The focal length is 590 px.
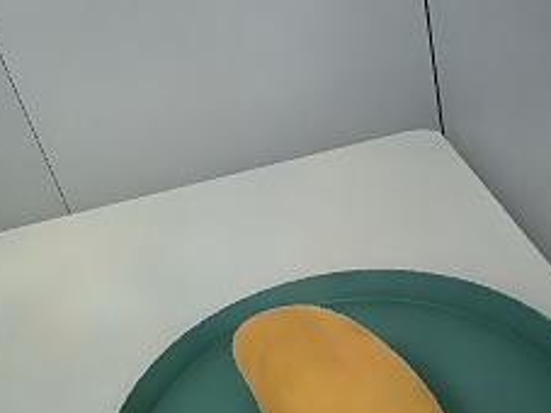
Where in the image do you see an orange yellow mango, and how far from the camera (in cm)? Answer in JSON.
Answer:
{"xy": [345, 372], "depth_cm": 23.9}

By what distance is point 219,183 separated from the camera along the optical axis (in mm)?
603

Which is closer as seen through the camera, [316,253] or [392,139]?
[316,253]

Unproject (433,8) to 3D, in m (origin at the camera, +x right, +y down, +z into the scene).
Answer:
(0.132, -0.170, 0.540)

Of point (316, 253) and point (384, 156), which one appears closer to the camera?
point (316, 253)

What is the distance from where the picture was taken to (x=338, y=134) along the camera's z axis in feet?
2.002

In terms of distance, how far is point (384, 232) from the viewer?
443 millimetres

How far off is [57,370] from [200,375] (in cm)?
11.1

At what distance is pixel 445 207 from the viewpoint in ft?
1.490

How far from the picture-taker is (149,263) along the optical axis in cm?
48.5

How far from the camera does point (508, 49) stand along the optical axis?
384 mm

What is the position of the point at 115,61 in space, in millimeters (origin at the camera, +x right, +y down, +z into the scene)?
(-159, -142, 573)

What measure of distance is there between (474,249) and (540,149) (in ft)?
0.236

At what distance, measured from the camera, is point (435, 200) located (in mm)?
467

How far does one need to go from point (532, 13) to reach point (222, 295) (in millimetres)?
251

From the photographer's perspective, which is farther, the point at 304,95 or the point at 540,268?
the point at 304,95

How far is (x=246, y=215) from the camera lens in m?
0.523
